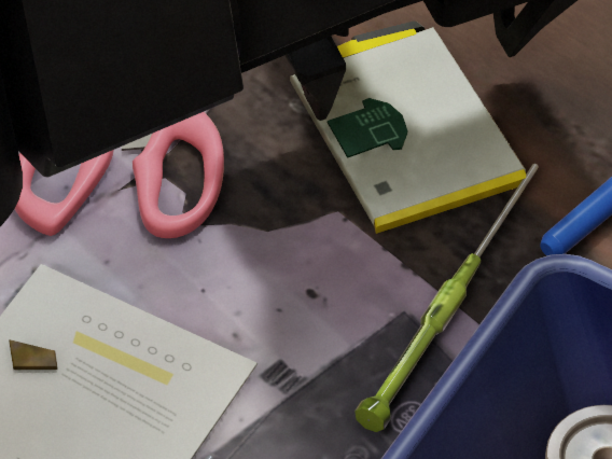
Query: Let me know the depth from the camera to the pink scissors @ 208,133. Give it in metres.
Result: 1.43 m.
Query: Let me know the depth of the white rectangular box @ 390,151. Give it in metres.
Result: 1.43 m.
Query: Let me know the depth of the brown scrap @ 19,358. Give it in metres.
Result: 1.36 m.
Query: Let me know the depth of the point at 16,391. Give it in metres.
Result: 1.35 m.
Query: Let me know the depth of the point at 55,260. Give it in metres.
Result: 1.40 m.
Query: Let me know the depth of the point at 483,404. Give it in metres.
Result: 1.29 m.
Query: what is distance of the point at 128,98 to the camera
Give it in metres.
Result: 1.15 m.
